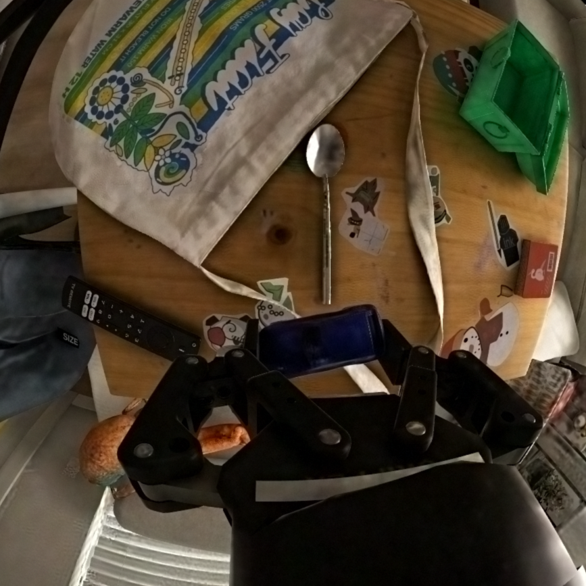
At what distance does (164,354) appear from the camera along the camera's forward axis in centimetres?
26.4

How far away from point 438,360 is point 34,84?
1861 mm

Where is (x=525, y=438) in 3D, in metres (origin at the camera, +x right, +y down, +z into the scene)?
(0.082, 0.050, 0.071)

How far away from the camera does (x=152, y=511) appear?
71.9 cm

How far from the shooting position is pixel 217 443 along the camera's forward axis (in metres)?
0.758

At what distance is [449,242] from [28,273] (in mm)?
488

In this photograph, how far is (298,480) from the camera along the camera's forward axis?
0.200 ft

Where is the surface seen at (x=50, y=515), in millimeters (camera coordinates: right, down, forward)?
(-946, 885, 626)

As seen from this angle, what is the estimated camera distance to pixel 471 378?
10.6cm

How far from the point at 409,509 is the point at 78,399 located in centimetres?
186.4

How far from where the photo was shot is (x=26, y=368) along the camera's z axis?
291mm

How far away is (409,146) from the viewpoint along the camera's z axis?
9.11 inches

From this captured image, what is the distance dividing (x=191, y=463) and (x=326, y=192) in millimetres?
225

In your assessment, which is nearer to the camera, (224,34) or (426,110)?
(224,34)

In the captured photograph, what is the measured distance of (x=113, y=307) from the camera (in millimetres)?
245

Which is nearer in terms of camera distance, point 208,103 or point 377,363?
point 208,103

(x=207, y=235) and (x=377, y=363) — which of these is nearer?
(x=207, y=235)
